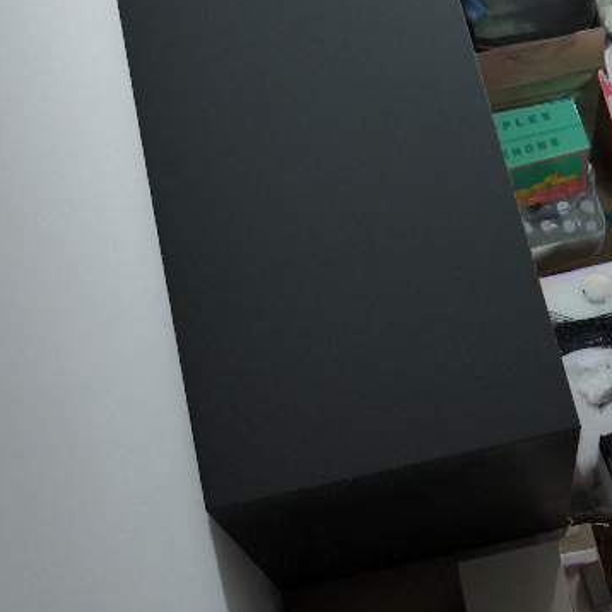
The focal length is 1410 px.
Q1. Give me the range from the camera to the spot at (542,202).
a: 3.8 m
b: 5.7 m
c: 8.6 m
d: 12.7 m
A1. a

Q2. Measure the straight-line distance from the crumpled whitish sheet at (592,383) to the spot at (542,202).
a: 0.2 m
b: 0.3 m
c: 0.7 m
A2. c

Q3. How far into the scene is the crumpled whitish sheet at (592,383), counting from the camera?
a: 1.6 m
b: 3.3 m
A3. b

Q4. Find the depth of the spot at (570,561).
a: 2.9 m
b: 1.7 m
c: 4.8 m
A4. a

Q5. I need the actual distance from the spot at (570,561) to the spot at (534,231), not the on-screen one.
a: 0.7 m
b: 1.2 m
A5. b

